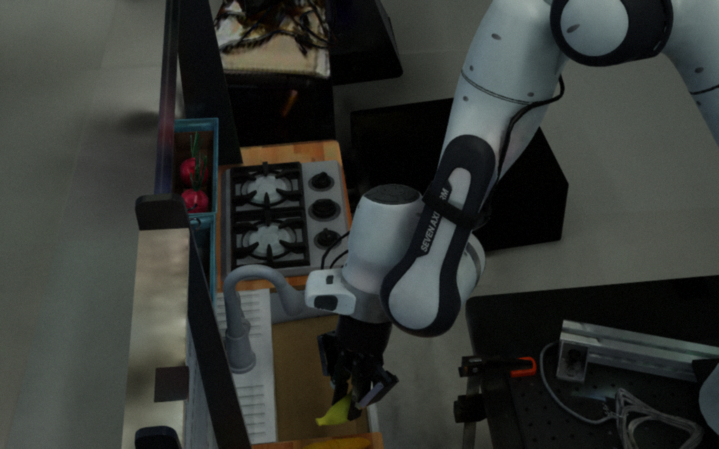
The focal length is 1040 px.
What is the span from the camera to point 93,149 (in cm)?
303.5

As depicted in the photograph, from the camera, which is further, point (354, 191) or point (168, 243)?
point (354, 191)

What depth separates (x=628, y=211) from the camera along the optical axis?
2.760 metres

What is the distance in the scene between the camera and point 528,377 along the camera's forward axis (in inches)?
57.68

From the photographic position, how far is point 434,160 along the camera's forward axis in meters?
2.646

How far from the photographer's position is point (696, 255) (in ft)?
8.637

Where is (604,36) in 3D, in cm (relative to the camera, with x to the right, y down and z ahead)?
(24.6, -18.9, 104.2)

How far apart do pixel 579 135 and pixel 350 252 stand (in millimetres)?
1798

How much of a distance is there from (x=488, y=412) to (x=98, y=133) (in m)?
1.975

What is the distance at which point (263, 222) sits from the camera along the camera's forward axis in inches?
75.32

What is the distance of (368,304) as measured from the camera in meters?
1.355

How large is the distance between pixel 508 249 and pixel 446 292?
4.859 ft

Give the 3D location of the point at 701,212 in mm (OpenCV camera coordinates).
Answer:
(904, -32, 2748)

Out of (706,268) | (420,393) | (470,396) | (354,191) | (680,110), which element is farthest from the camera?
(680,110)

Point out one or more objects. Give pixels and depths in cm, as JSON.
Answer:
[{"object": "sink faucet", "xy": [236, 327], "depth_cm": 162.4}, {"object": "grey cable", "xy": [542, 372], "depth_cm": 146.3}]

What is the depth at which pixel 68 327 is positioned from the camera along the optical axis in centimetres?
253.0

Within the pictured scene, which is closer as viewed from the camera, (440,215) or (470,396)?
(440,215)

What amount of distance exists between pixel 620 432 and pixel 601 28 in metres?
0.595
